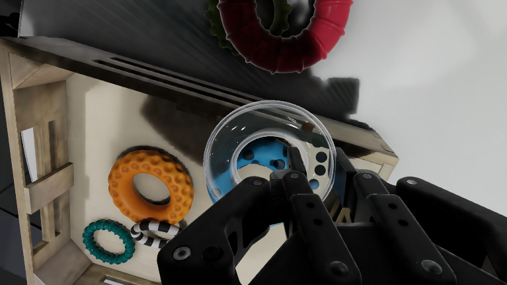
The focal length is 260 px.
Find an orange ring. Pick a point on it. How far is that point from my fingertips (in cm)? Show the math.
Where the fingertips would meet: pixel (316, 160), depth ≈ 17.0 cm
Orange ring: pixel (182, 194), depth ≈ 25.0 cm
Ahead = object depth − fingertip depth = 25.0 − 17.0 = 8.0 cm
Right of the fingertips ≈ -11.4 cm
Down from the fingertips ≈ 4.0 cm
Straight-line distance = √(ahead² + right² + down²) = √(8.0² + (-11.4)² + 4.0²) = 14.5 cm
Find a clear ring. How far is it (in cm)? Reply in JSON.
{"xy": [302, 124], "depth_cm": 14.2}
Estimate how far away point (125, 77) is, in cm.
18.2
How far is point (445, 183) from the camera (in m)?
0.240
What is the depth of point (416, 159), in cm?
23.5
